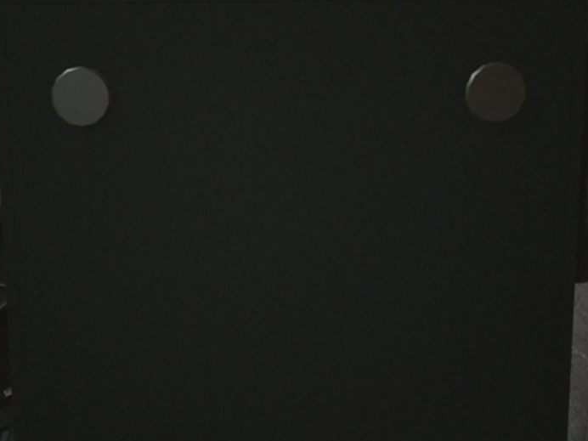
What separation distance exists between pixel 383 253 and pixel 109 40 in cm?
4.0

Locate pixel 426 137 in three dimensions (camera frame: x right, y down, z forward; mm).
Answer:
(15, -10, 91)

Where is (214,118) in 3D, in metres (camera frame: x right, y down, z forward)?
(-0.009, -0.012, 0.090)

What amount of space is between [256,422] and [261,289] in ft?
0.05

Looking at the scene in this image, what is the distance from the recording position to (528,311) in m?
0.10

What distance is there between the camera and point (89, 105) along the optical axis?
3.50 inches

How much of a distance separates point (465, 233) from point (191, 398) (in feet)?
0.12

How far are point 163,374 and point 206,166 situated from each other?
1.01 inches

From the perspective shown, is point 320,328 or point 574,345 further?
point 574,345

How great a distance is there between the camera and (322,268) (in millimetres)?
93

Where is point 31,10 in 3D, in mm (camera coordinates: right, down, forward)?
(-30, -24, 88)

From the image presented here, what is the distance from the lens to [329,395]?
0.10 m

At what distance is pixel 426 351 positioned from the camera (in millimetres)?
95

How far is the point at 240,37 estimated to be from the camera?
0.292ft

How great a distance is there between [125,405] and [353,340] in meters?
0.03

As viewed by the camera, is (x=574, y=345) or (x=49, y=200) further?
(x=574, y=345)

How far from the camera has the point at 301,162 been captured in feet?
0.30

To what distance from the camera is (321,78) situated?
0.09 meters

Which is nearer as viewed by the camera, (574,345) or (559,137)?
(559,137)

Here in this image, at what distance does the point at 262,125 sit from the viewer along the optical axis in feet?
0.30

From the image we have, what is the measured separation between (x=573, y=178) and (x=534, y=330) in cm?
1.8
